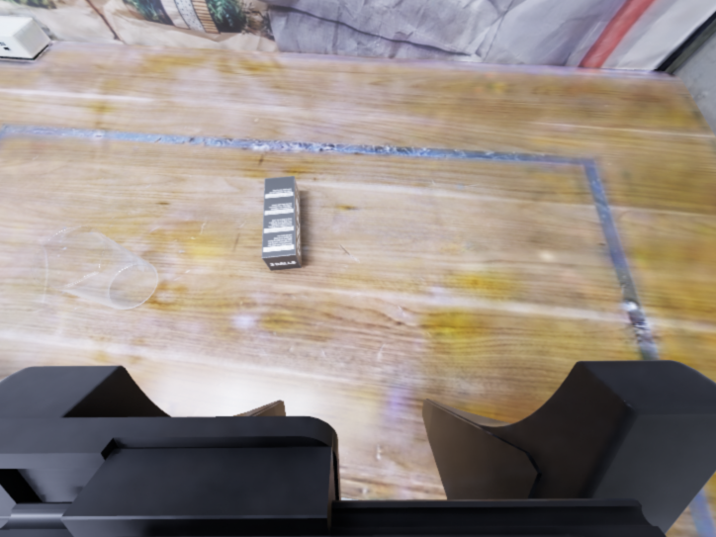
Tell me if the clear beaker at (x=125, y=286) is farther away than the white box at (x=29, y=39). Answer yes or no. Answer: no
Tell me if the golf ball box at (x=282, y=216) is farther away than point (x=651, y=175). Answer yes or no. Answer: no
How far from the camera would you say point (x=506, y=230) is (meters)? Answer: 0.414 meters
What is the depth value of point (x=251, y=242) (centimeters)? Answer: 40.4 centimeters
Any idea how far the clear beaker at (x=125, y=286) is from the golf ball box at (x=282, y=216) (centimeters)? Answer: 20.3 centimeters
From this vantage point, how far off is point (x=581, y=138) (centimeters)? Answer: 48.8 centimeters
